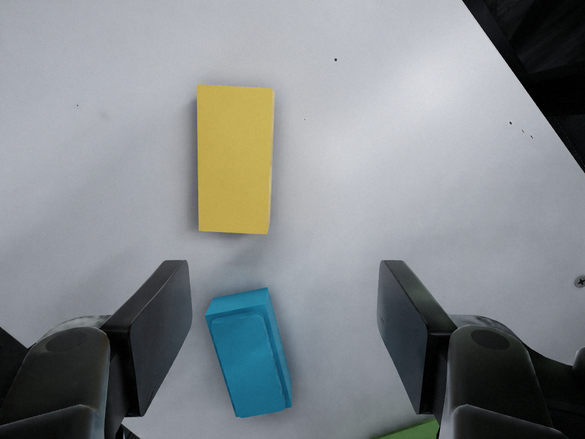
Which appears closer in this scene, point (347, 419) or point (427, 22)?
point (427, 22)

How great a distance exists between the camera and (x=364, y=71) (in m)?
0.17

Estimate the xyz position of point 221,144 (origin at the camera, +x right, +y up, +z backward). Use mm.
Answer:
(-31, 33, -152)

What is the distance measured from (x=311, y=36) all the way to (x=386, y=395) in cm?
20.5

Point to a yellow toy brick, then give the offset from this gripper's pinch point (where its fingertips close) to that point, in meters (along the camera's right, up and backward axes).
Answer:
(245, 207), offset (-0.019, 0.026, -0.049)

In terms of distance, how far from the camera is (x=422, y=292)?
81 millimetres

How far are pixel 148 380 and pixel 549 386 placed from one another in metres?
0.08

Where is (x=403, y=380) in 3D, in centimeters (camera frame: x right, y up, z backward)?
(2.6, -3.8, -8.3)

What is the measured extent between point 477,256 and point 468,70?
96 millimetres

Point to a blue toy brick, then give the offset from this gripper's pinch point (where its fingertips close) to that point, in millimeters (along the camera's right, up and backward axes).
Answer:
(252,351), offset (-18, -46, -67)

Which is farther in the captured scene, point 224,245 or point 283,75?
point 224,245

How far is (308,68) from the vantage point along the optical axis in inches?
6.57

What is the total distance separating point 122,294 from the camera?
0.20 m

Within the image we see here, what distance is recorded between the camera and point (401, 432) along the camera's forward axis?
0.21m

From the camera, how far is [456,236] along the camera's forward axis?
0.615 feet

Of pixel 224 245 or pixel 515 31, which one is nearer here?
pixel 224 245

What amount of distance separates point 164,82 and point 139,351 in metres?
0.14

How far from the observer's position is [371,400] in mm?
213

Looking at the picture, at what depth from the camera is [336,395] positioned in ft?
0.70
